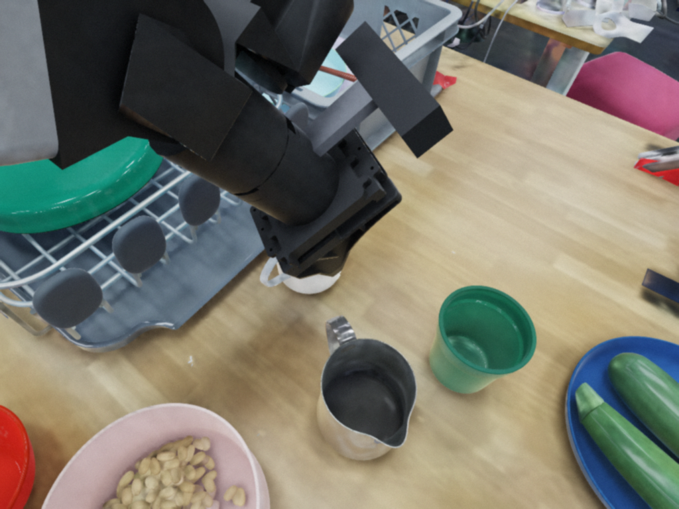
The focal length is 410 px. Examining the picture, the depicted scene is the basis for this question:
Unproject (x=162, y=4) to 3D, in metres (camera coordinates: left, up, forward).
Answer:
(0.056, 0.079, 0.129)

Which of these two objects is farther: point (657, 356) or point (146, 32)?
point (657, 356)

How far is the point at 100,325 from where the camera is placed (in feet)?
1.211

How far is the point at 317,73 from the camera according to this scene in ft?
2.117

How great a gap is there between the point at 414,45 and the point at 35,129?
1.539 ft

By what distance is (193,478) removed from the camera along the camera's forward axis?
308 mm

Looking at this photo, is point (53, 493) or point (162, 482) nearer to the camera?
point (53, 493)

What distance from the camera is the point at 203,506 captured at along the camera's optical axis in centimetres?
30.5

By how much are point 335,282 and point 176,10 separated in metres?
0.319

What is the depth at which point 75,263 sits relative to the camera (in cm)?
40.1

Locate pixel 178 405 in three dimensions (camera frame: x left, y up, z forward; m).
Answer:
(0.107, -0.101, 0.270)

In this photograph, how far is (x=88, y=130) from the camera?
131 millimetres

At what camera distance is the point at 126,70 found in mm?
132

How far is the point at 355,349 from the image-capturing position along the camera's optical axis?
32.3cm

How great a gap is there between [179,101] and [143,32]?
0.078ft

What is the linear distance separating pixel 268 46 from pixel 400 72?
8.1 cm

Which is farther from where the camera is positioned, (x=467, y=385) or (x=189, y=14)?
(x=467, y=385)
